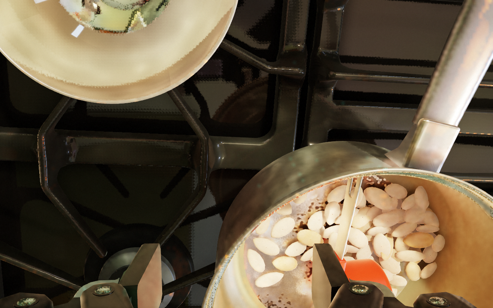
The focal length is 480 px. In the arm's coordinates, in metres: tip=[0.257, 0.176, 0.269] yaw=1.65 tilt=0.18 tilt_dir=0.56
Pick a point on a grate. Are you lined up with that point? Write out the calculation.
Grate: pixel (336, 111)
Where the gripper would land: (220, 128)
Error right in the picture ≈ 0.079 m
Error up in the picture ≈ 0.019 m
Picture right, in the arm's axes = (cos(yaw), sin(yaw)) = (cos(1.65), sin(1.65)) = (-0.079, 0.997)
Picture up, in the arm's axes = (-sin(yaw), cos(yaw)) = (-0.997, -0.079)
Move = error right × picture right + error up × picture up = 0.079 × (-0.079, 0.997) + 0.019 × (-0.997, -0.079) = (-0.025, 0.077) m
Goal = tip + move = (0.257, 0.176) + (-0.025, 0.077) = (0.232, 0.253) m
Distance to move = √((-0.025)² + 0.077²) = 0.081 m
Lined up (within 0.02 m)? 0.081 ≥ 0.02, so no
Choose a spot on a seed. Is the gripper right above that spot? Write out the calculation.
Seed: pixel (263, 243)
Where the gripper would land: (220, 128)
Error right in the picture ≈ 0.025 m
Error up in the picture ≈ -0.060 m
Picture right, in the arm's axes = (cos(yaw), sin(yaw)) = (cos(1.65), sin(1.65)) = (-0.079, 0.997)
Picture up, in the arm's axes = (-sin(yaw), cos(yaw)) = (-0.997, -0.079)
Move = error right × picture right + error up × picture up = 0.025 × (-0.079, 0.997) + (-0.060) × (-0.997, -0.079) = (0.058, 0.030) m
Goal = tip + move = (0.257, 0.176) + (0.058, 0.030) = (0.315, 0.206) m
Distance to move = √(0.058² + 0.030²) = 0.065 m
Lined up (within 0.02 m)? 0.065 ≥ 0.02, so no
